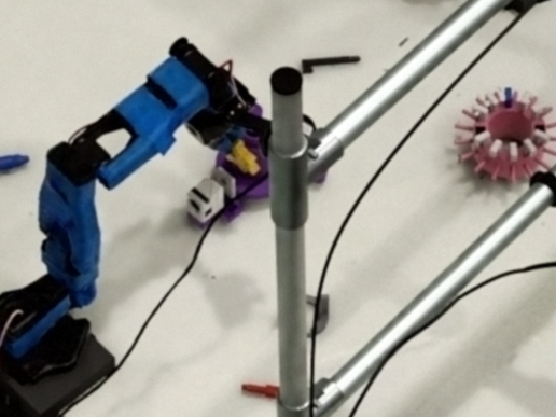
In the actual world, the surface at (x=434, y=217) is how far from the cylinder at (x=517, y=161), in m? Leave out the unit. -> 0.10
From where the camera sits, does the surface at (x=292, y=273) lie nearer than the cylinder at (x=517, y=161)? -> Yes
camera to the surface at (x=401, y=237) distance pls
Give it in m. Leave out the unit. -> 4.11
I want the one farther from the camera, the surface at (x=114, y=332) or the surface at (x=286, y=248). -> surface at (x=114, y=332)
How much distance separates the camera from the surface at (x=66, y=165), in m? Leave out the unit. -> 3.84
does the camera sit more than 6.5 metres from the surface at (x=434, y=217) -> No
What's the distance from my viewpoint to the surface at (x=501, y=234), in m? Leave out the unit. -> 3.80
